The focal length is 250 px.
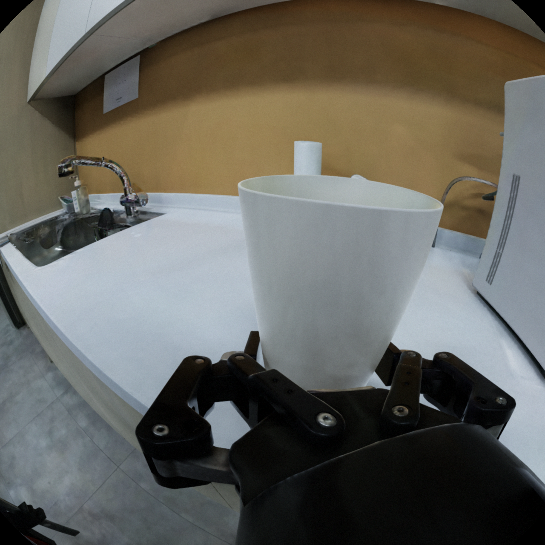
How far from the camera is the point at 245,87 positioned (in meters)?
0.591

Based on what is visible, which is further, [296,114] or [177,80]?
[177,80]

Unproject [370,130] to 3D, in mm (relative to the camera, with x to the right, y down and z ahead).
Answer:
(245, -357, 523)

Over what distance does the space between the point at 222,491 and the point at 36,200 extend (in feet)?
5.113

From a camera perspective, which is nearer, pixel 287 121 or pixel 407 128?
pixel 407 128

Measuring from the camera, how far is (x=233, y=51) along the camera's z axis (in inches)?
21.38

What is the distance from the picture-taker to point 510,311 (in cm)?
24.4

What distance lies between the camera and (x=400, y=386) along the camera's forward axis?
7.8 centimetres

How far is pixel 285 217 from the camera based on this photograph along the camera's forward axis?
0.071 m

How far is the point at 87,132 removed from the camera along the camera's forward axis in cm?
94.3

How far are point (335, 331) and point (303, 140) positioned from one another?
64.4 cm

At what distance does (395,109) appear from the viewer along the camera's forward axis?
471 mm

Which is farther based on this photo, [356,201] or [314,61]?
[314,61]

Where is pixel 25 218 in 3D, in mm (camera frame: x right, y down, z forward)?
(-1339, -292, 859)

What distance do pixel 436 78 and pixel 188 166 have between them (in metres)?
0.809

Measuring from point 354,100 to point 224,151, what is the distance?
417 millimetres

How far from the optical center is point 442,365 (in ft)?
0.328
